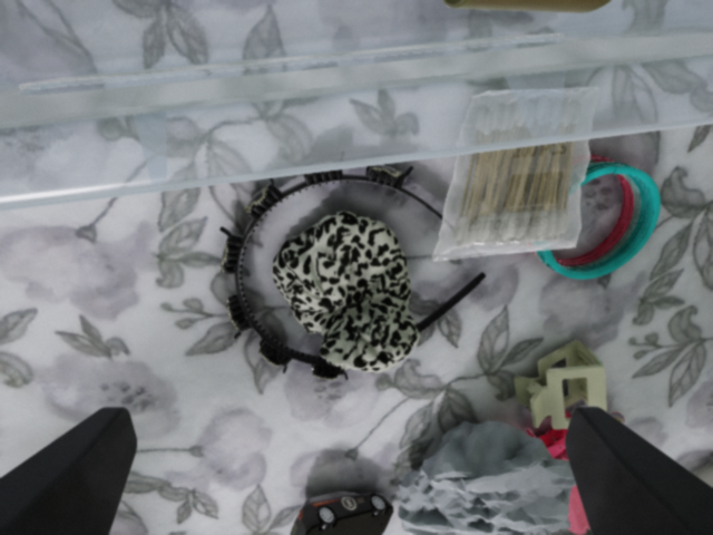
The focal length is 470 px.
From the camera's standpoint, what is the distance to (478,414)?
0.323m

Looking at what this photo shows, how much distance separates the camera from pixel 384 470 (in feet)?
1.080

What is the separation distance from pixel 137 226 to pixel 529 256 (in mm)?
222

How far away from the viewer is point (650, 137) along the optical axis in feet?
0.871

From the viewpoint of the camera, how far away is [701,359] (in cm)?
33.8

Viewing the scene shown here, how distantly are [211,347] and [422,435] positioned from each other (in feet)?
0.514

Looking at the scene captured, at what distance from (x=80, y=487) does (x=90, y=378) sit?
22.6 centimetres

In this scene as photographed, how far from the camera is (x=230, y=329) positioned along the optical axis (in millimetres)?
268

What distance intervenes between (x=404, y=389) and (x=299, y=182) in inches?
5.98

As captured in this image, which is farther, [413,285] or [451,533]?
[451,533]

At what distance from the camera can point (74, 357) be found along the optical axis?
0.850 feet

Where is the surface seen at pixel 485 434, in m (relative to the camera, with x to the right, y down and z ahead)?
(0.080, 0.104, 0.291)

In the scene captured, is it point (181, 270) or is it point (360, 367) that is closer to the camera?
point (360, 367)

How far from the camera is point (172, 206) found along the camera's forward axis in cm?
23.7

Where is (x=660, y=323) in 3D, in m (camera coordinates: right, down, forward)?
(0.208, 0.039, 0.319)

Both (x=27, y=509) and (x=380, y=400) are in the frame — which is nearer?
(x=27, y=509)

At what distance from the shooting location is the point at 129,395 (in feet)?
0.898
